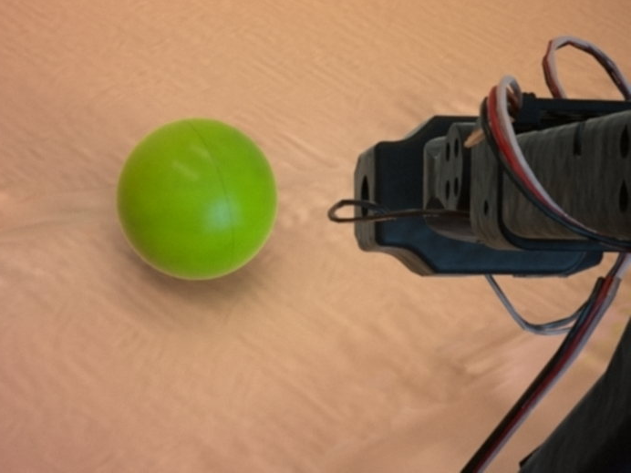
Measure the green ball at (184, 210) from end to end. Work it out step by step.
Actual size ≈ 6.1 cm
Edges: (139, 256), (253, 141)
Size in the image = √((253 − 139)² + (256 − 141)²) = 162 px
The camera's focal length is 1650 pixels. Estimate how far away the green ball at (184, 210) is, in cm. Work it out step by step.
Distance = focal length × actual size ÷ size in the image = 1650 × 6.1 ÷ 162 = 62.1 cm
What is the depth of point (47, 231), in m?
0.66
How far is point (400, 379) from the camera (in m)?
0.61
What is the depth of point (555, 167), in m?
0.34
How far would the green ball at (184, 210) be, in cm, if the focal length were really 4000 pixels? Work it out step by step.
Distance = focal length × actual size ÷ size in the image = 4000 × 6.1 ÷ 162 = 150.6 cm
